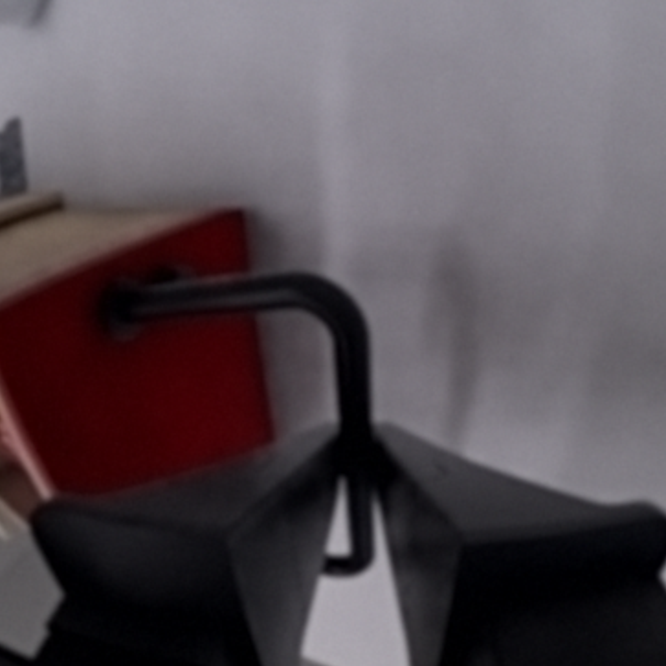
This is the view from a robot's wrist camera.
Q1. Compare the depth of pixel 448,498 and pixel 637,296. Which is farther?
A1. Pixel 637,296

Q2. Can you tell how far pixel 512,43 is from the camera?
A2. 9.0 centimeters

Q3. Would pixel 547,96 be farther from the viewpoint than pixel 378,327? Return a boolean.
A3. False

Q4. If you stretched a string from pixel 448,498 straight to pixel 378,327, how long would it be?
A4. 9.5 centimeters

